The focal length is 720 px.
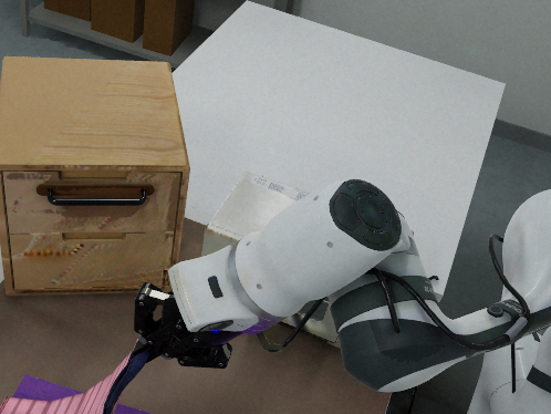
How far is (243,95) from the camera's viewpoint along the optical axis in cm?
206.9

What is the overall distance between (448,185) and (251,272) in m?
1.354

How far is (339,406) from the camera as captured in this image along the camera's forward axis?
132.4cm

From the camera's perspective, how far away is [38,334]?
1.314 metres

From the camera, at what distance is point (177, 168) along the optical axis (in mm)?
1247

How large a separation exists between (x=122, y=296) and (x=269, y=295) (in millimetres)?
839

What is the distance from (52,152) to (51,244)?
0.190 metres

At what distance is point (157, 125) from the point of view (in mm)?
1320

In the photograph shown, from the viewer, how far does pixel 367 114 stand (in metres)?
2.107

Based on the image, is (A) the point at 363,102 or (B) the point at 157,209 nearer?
(B) the point at 157,209

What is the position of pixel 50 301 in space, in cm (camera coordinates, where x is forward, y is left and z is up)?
(137.9, 44.5, -18.6)

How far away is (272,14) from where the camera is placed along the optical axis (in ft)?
8.126

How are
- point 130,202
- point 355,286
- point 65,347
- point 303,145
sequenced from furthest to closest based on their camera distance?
point 303,145 → point 65,347 → point 130,202 → point 355,286

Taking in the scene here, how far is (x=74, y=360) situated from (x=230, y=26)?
1403 mm

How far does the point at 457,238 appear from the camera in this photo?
5.772ft

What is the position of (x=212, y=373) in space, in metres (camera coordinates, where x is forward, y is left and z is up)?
(1.325, 0.117, -0.312)

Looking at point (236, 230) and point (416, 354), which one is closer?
point (416, 354)
